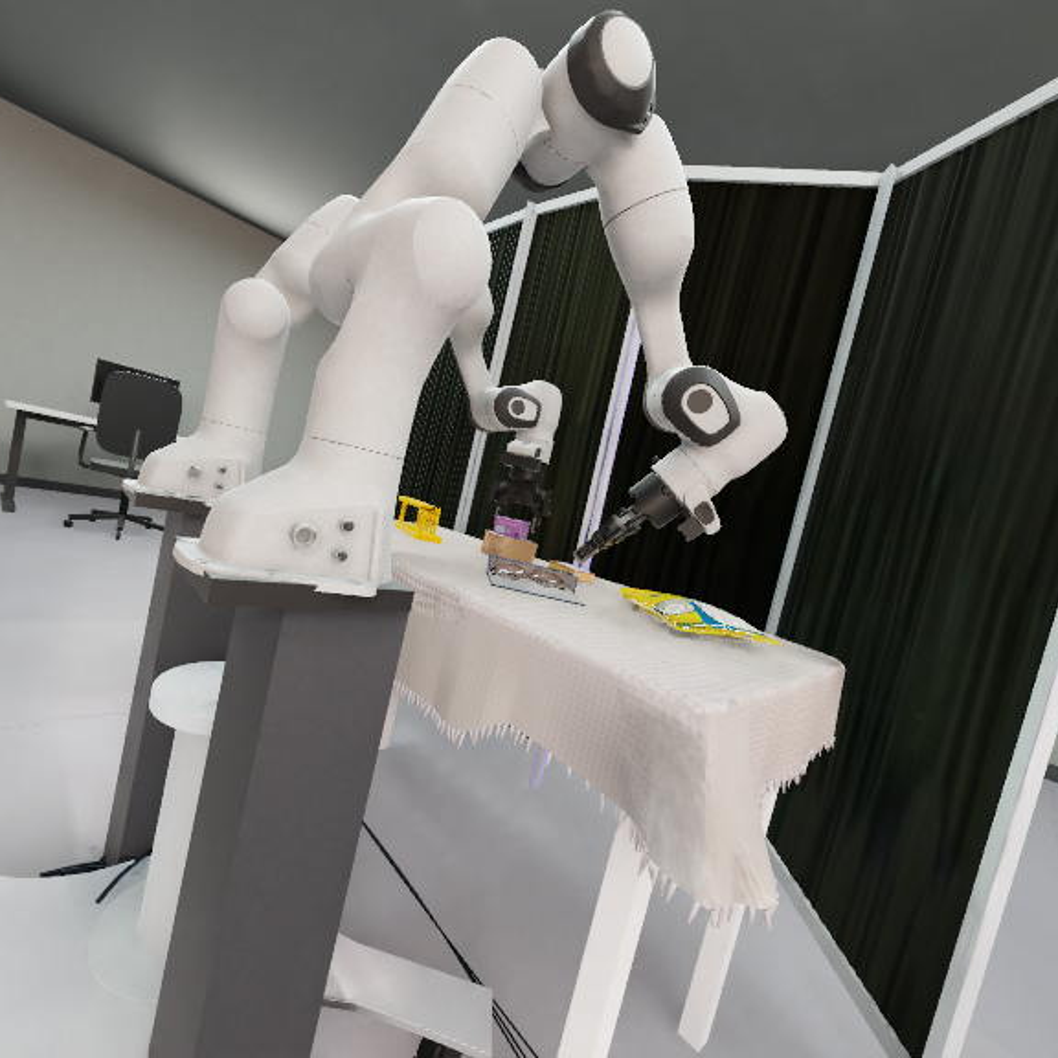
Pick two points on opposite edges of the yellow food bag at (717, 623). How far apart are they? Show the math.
Real span ≈ 24.4 cm
Endpoints: (622, 596), (772, 639)
Apparent span = √((772 - 622)² + (639 - 596)²) = 156 px
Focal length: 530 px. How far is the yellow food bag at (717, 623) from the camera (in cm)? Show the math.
Depth = focal length · real span / apparent span = 530 · 24.4 / 156 = 82.9 cm
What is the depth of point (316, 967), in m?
0.60
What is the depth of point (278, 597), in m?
0.47
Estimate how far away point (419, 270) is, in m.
0.47
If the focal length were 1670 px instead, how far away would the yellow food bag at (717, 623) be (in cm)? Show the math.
Depth = focal length · real span / apparent span = 1670 · 24.4 / 156 = 261.2 cm
